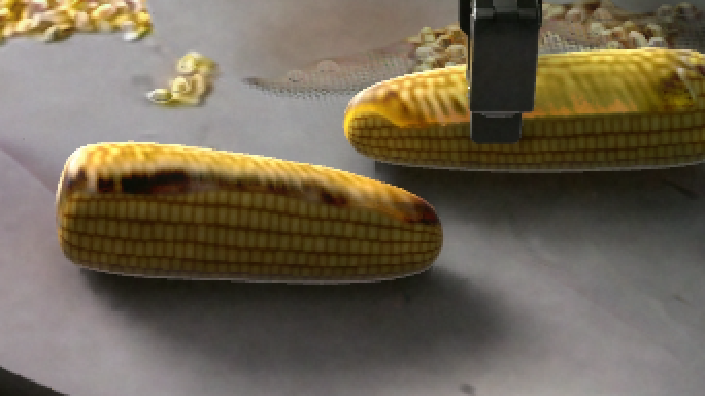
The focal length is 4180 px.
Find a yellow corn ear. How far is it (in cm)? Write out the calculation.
Position in the image: (256, 219)
Edges: (55, 206), (440, 223)
Size in pixels = √((440 - 55)² + (223 - 206)²) = 385 px
Actual size ≈ 16.3 cm
Depth = focal length · actual size / size in pixels = 4180 · 16.3 / 385 = 177.0 cm
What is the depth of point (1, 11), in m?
1.934
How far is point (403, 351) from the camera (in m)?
1.748
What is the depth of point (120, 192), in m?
1.756
